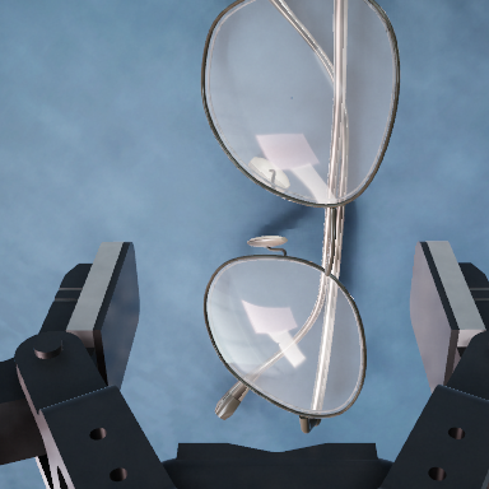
> Quick sanity check: is the glasses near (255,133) closer than 0.7 in to the end effector tips? Answer yes or no.
No
> How far is it, along the gripper's heading, from the fingertips to point (130,399)? Use a full sentence.
Measured along the approach axis, the fingertips are short of point (130,399) by 1.3 in.
> What forward distance along the tool axis separates the fingertips from point (434,150)? Use a full sentence.
Only counting the approach direction, point (434,150) is forward of the fingertip plane by 1.3 in.
> lateral/vertical alignment correction for point (130,399)
Use a full sentence.
Relative to where the gripper currently aims, point (130,399) lies 1.8 in to the left and 2.6 in down.
> If I want the fingers aimed exactly at point (434,150), how do I shift them without going forward? Use a full sentence.
The lateral and vertical move bringing the gripper in line with point (434,150) is 1.7 in to the right and 0.7 in up.
